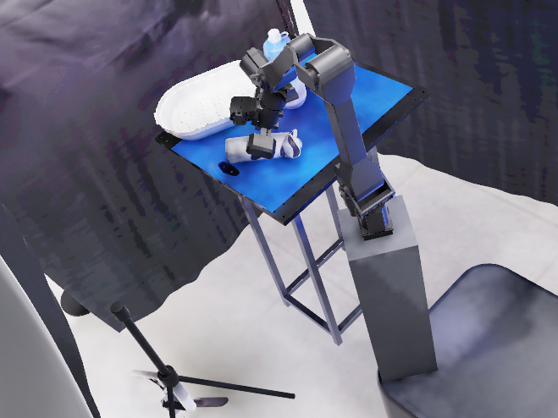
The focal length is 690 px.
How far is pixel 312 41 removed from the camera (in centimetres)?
120.7

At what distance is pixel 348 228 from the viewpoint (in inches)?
56.13

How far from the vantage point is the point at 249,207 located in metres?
1.902

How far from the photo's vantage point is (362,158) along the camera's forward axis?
1.286 meters

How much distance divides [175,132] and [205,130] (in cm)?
7.3

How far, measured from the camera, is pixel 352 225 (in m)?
1.429

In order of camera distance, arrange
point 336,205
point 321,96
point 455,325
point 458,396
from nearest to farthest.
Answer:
point 321,96
point 458,396
point 455,325
point 336,205

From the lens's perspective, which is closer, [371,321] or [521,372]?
[371,321]

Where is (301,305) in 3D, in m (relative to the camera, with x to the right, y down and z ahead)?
(0.072, 0.302, 2.170)

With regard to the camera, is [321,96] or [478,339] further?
[478,339]

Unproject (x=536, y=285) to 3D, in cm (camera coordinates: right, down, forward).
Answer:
(67.2, 20.0, 181.8)

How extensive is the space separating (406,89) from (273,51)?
334 millimetres

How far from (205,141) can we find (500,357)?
90.2 centimetres

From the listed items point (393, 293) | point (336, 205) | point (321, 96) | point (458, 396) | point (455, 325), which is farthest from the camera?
point (336, 205)

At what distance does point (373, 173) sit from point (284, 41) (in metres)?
0.457

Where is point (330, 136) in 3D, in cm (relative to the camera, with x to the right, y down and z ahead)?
(12.1, -16.9, 162.0)

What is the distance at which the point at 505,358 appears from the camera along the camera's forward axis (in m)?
1.700

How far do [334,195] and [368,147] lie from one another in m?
0.587

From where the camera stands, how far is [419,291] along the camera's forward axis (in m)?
1.469

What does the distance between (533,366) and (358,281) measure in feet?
1.841

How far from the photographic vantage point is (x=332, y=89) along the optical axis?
3.806ft

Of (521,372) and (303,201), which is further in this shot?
(521,372)

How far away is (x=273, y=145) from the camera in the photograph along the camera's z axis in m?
1.496
